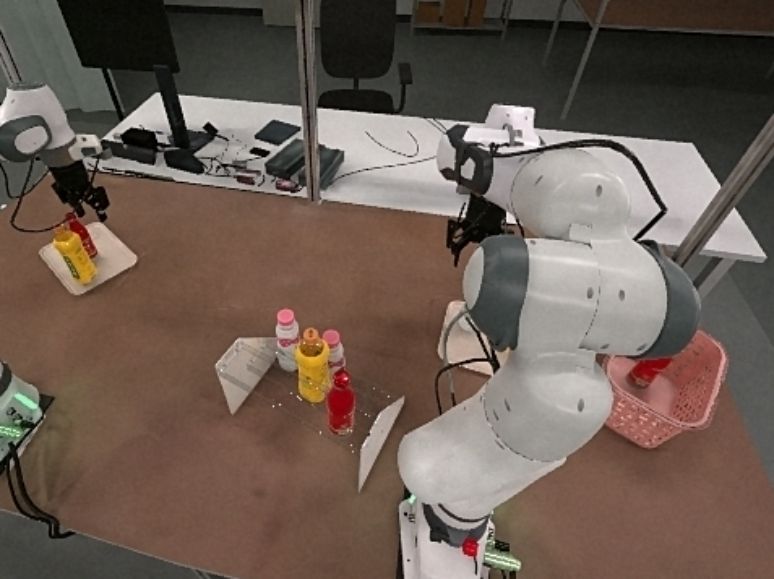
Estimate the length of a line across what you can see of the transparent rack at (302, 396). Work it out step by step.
Actual size ≈ 39.0 cm
Opposite edges: (216, 363), (382, 445)
Apparent size = √((382 - 216)² + (445 - 363)²) = 185 px
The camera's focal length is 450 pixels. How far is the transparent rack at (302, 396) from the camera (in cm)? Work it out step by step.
Distance from the camera = focal length · actual size / apparent size = 450 · 39.0 / 185 = 94.9 cm
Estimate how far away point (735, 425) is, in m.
1.043
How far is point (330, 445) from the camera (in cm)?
103.0
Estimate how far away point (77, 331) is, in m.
1.279
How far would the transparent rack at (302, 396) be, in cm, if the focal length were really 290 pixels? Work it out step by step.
Distance from the camera = focal length · actual size / apparent size = 290 · 39.0 / 185 = 61.1 cm
